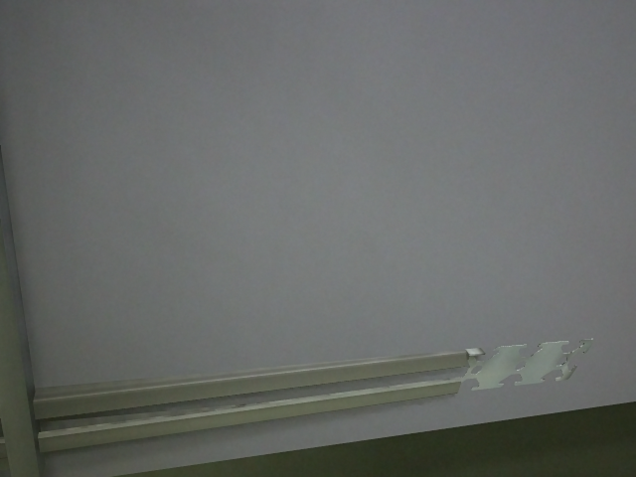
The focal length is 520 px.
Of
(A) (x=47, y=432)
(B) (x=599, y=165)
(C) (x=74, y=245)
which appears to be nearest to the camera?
(C) (x=74, y=245)

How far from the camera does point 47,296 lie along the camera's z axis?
19.7cm

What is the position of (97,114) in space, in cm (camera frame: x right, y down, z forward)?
(-7.3, -4.1, 17.3)

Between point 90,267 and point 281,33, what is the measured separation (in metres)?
0.111

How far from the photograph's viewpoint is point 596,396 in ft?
1.094

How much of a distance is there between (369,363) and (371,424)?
48mm

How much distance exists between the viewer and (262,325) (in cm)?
23.3

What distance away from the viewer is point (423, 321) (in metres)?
0.260

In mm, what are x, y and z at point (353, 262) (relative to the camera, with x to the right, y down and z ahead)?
(16, 11, 231)

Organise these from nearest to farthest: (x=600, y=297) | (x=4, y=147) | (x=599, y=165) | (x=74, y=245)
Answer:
1. (x=4, y=147)
2. (x=74, y=245)
3. (x=599, y=165)
4. (x=600, y=297)

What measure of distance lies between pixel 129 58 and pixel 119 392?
0.135 meters

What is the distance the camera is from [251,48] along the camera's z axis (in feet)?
0.580

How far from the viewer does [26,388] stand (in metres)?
0.200

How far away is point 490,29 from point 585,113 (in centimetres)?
6.5

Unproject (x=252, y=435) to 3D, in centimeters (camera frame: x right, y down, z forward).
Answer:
(-3.3, 9.9, 26.3)

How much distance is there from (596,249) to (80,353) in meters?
0.251

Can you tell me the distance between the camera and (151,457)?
0.250 metres

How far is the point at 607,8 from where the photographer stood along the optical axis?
20.8 centimetres

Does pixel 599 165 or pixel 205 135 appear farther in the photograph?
pixel 599 165

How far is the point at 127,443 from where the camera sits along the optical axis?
0.242 m

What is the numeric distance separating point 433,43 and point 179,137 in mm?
100

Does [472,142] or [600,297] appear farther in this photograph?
[600,297]

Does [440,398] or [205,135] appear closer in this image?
[205,135]
